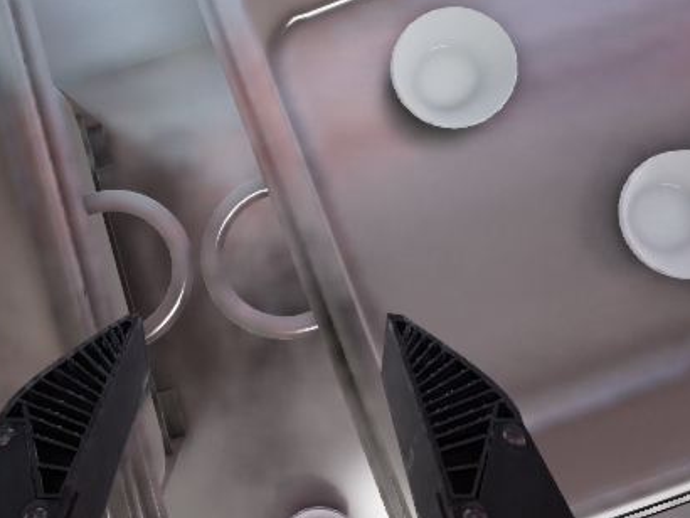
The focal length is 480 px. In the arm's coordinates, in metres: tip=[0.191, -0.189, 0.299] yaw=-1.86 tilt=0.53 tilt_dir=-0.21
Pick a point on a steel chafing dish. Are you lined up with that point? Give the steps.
Steel chafing dish: at (91, 274)
Where the gripper would land: (289, 274)
Error right in the picture ≈ -0.090 m
Error up in the picture ≈ 0.012 m
Picture right, in the arm's axes = (cos(yaw), sin(yaw)) = (cos(-1.86), sin(-1.86)) = (-0.285, -0.958)
Picture up, in the arm's axes = (-sin(yaw), cos(yaw)) = (0.958, -0.285)
Move = error right × picture right + error up × picture up = -0.090 × (-0.285, -0.958) + 0.012 × (0.958, -0.285) = (0.037, 0.083) m
New position = tip + move = (0.191, -0.189) + (0.037, 0.083) = (0.228, -0.106) m
Distance to move = √(0.037² + 0.083²) = 0.091 m
Lined up (within 0.02 m)? 0.091 ≥ 0.02, so no
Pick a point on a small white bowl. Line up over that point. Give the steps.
Small white bowl: at (441, 64)
Where the gripper would land: (289, 274)
Error right in the picture ≈ 0.098 m
Error up in the picture ≈ 0.137 m
Picture right, in the arm's axes = (cos(yaw), sin(yaw)) = (cos(-1.86), sin(-1.86)) = (-0.285, -0.958)
Picture up, in the arm's axes = (-sin(yaw), cos(yaw)) = (0.958, -0.285)
Move = error right × picture right + error up × picture up = 0.098 × (-0.285, -0.958) + 0.137 × (0.958, -0.285) = (0.103, -0.133) m
New position = tip + move = (0.191, -0.189) + (0.103, -0.133) = (0.294, -0.322) m
Distance to move = √(0.103² + (-0.133)²) = 0.168 m
Lined up before moving (within 0.02 m)? 0.168 ≥ 0.02, so no
